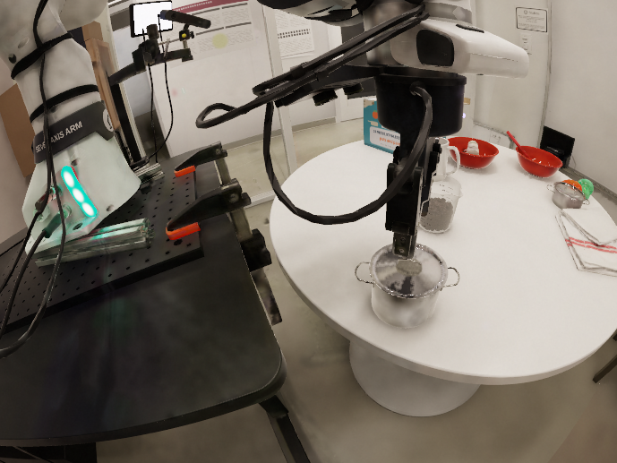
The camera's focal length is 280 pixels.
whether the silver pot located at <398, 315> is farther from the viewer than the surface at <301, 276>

no

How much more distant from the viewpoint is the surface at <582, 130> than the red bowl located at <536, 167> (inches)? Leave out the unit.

10.1

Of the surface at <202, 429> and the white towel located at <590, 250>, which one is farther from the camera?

surface at <202, 429>

